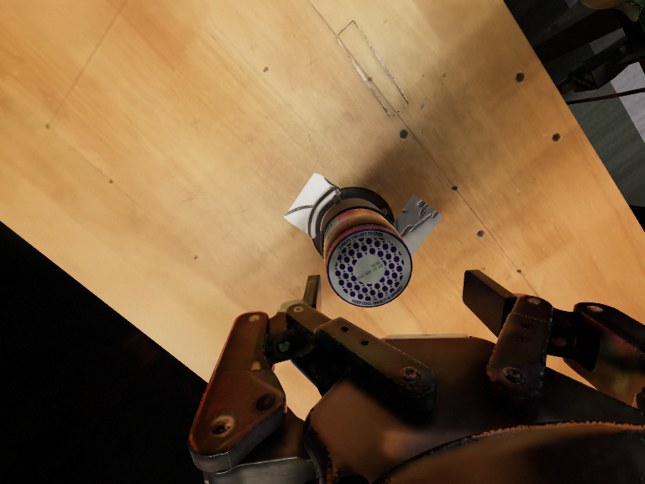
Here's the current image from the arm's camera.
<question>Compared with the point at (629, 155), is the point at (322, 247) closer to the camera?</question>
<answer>yes</answer>
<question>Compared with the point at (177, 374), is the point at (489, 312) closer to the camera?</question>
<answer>yes</answer>
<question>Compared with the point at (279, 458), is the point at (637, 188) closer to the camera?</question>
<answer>no</answer>
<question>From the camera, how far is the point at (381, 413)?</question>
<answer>~6.6 cm</answer>
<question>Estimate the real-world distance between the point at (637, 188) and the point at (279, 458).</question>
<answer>~180.7 cm</answer>
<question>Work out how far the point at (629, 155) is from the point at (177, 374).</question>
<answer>~186.2 cm</answer>
